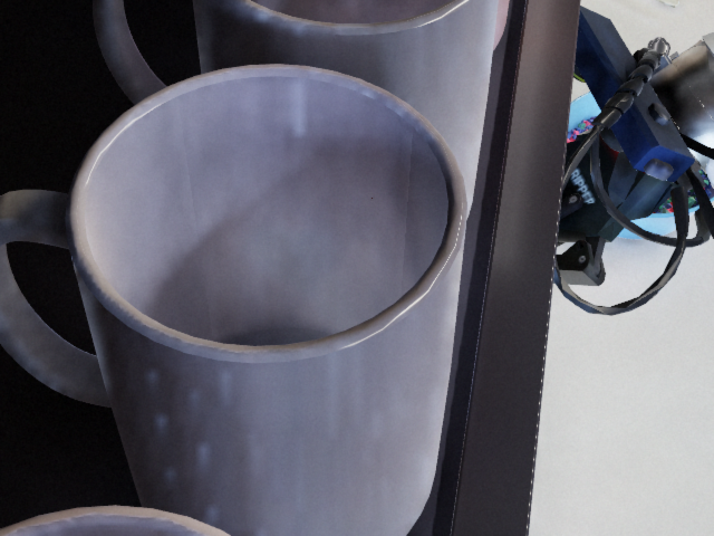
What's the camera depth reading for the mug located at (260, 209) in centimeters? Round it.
31 cm
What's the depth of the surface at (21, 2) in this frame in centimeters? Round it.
44 cm
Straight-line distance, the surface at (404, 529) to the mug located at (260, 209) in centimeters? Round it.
9 cm
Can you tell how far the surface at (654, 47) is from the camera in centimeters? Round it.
127 cm
